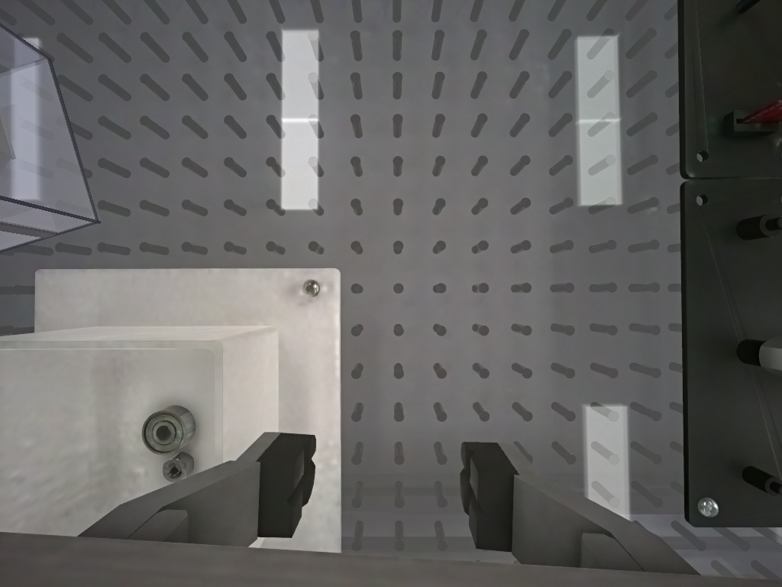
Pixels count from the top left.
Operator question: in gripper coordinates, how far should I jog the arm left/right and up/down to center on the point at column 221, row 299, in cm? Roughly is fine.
The alignment correction needed for the point at column 221, row 299 in the end effector's frame is 10 cm to the left and 5 cm up.
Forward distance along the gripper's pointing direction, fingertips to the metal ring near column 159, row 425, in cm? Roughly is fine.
Approximately 6 cm.
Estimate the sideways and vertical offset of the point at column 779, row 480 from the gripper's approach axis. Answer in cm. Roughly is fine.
To center the point at column 779, row 480 on the tool axis, the gripper moves 21 cm to the right and 5 cm down.
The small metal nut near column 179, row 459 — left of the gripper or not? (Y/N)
Y
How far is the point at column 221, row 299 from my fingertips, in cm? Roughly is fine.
13 cm, roughly.
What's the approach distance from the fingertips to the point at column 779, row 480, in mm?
Roughly 70 mm ahead of the tips.
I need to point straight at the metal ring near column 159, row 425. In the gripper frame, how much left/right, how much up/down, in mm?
It's 126 mm to the left and 20 mm down.
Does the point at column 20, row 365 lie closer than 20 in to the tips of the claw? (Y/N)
Y
